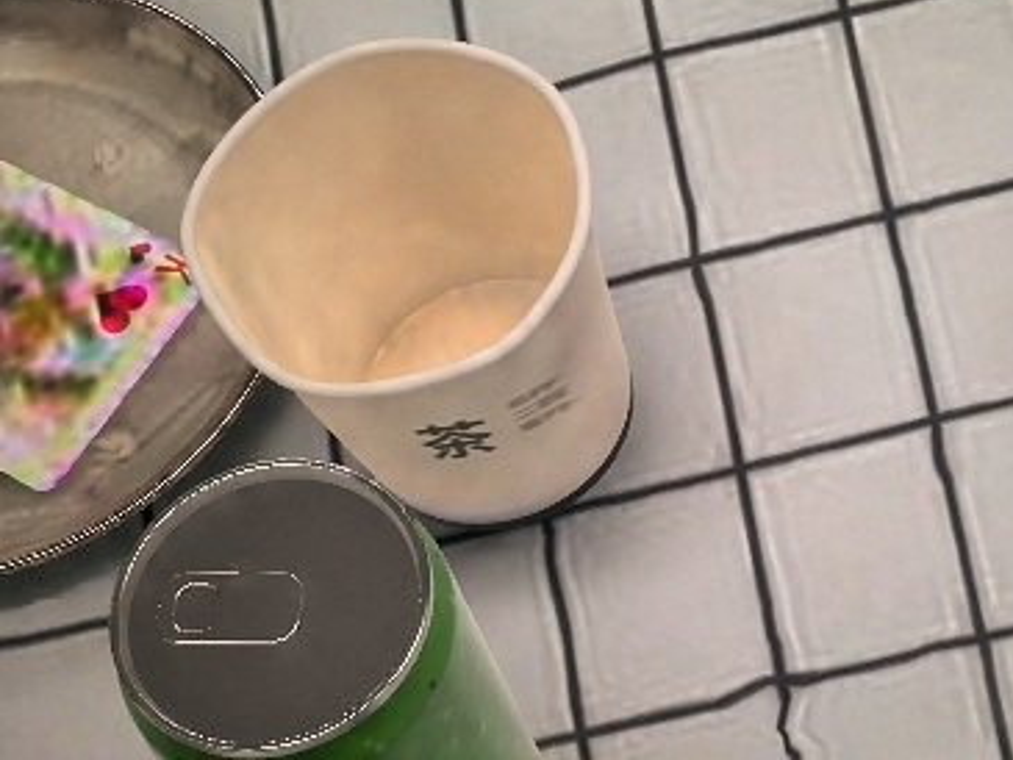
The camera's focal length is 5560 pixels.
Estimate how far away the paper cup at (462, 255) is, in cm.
98.5
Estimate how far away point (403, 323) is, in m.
1.07
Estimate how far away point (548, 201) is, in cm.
103.5
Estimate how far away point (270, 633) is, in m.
0.88
